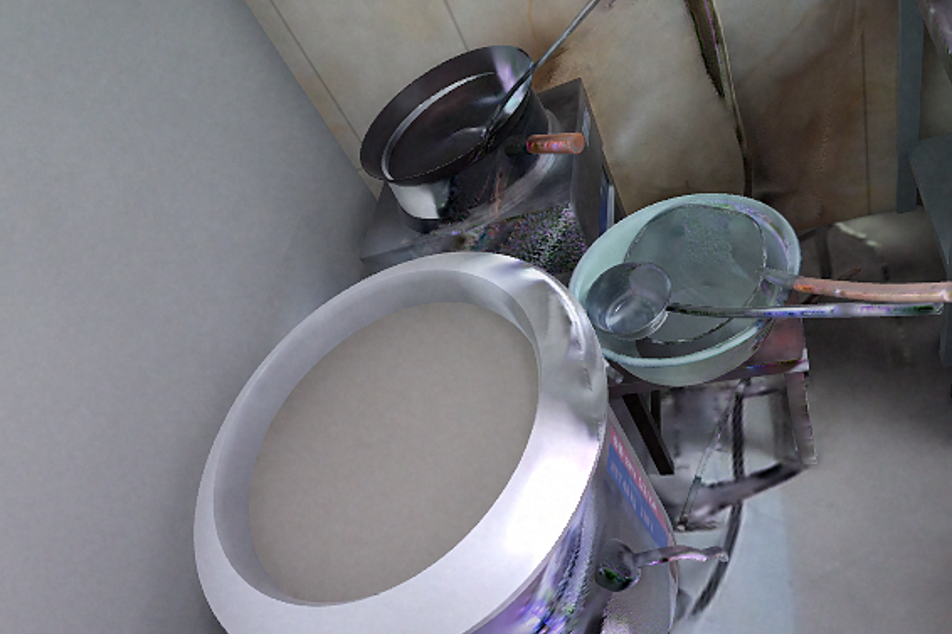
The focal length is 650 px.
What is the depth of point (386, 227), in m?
1.57
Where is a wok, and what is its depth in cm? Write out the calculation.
Position in the image: (421, 157)
Endpoints: (366, 172), (532, 62)
Span in pixels = √((532 − 366)² + (172 − 62)²) = 199 px
True span ≈ 42.2 cm
Distance = focal length × true span ÷ span in pixels = 650 × 42.2 ÷ 199 = 137.8 cm
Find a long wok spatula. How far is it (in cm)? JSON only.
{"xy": [560, 41], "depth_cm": 131.1}
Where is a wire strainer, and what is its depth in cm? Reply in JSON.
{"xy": [692, 246], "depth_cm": 127.4}
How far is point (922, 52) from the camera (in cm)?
134.5
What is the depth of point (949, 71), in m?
0.91
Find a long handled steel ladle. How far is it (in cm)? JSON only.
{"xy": [638, 290], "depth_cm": 129.4}
